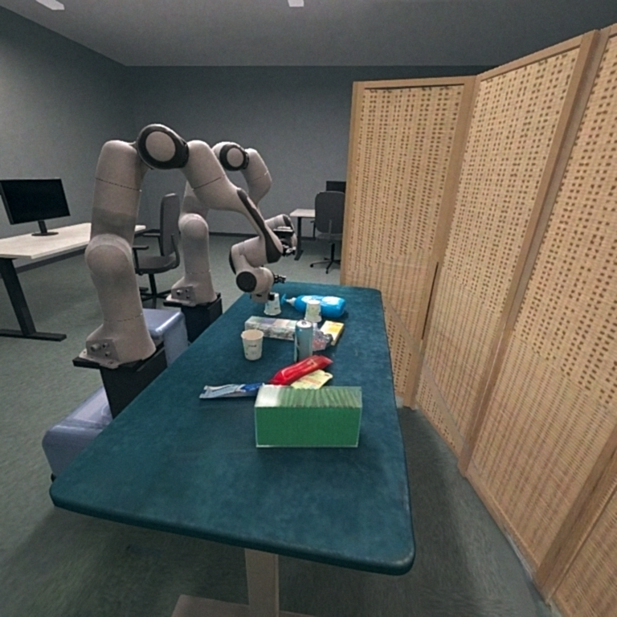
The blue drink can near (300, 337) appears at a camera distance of 99.1cm.
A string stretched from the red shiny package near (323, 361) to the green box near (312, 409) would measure 32.5cm.
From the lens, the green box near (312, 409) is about 69.0cm away.
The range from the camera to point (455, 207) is 148.1cm.
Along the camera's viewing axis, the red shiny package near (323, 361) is 100.9cm out.
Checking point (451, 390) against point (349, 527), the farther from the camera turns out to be point (451, 390).
